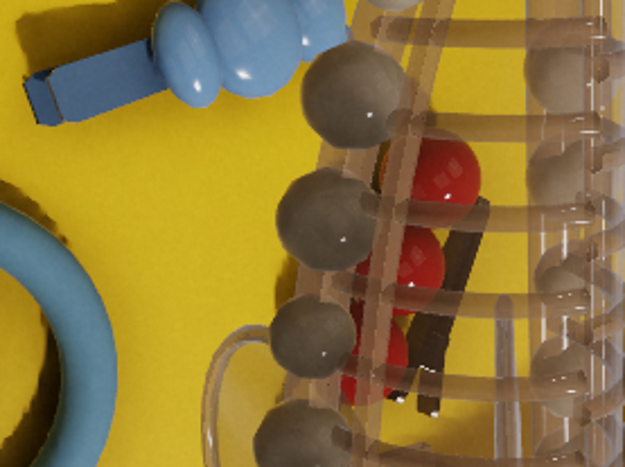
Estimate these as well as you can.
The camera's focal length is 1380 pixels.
From the camera, how far is the blue hair clip at pixel (231, 48)?
Answer:
It's about 226 millimeters away.
Judging from the image, how far is the spot at pixel (292, 152) from the blue hair clip at pixel (231, 48)?
Answer:
About 27 millimeters, straight-line.
What distance is there between the spot at pixel (53, 251) and the spot at pixel (296, 188)?
Answer:
About 141 millimeters, straight-line.
Depth estimate for the spot at pixel (147, 265), please.
Answer:
Close to 237 millimeters.
From the camera, how far is the spot at pixel (296, 188)?
Answer:
85 millimeters from the camera.
How far into the scene is the spot at pixel (53, 251), counting from the camera?
Answer:
It's about 221 millimeters away.
Looking at this photo, what's the depth of the spot at pixel (59, 177)?
Answer:
Its depth is about 230 millimeters.
Give the 3D distance separating the spot at pixel (59, 177) and the spot at pixel (147, 265).
Answer:
Somewhere around 21 millimeters.
